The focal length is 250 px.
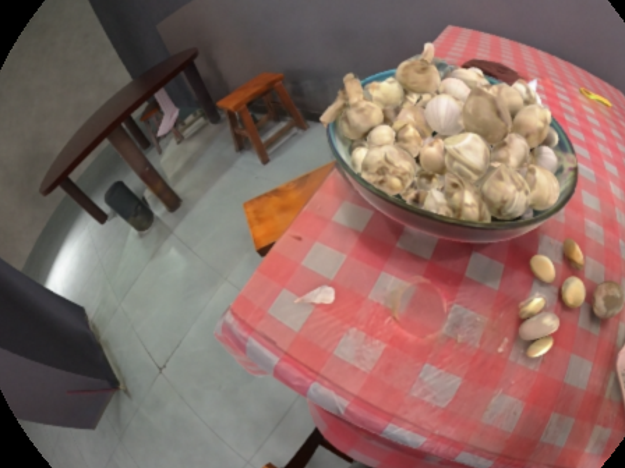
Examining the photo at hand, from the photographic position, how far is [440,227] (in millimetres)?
156

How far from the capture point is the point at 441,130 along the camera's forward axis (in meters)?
0.197

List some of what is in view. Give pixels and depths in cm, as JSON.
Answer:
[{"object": "stool", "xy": [249, 92], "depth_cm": 124.1}, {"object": "garlic bulb", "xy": [476, 117], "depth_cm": 15.5}]

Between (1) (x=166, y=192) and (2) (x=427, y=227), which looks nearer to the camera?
(2) (x=427, y=227)

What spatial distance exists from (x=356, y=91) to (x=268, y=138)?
1.368m

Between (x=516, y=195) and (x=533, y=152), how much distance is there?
0.323ft

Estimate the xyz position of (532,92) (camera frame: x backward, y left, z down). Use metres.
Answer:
(-0.164, -0.236, -0.154)

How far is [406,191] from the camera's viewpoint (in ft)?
0.681

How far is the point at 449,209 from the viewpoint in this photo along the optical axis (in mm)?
161

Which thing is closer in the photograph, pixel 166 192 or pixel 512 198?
pixel 512 198

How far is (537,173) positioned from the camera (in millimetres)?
131

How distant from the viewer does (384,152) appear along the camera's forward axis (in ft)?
0.590

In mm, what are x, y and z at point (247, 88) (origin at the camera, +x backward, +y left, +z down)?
(-1288, 398, -864)

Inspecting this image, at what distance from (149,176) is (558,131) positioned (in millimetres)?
1690

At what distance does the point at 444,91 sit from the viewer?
212 millimetres

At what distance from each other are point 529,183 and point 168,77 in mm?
1595

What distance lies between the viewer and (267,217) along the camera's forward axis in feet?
2.287

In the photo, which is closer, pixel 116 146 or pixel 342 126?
pixel 342 126
